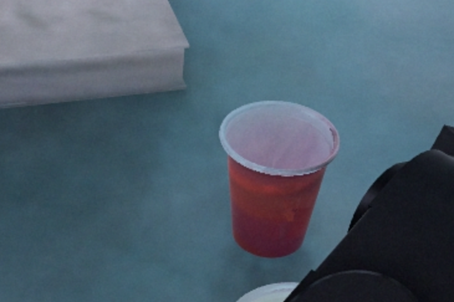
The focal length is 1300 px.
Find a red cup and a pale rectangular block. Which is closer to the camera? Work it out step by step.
Red cup: at (277, 153), depth ≈ 84.5 cm
Pale rectangular block: at (15, 54), depth ≈ 93.1 cm
Comparison: 84.5 < 93.1
Closer to the camera: red cup
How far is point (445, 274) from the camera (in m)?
0.398
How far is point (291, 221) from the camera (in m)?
0.807
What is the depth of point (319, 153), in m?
0.825
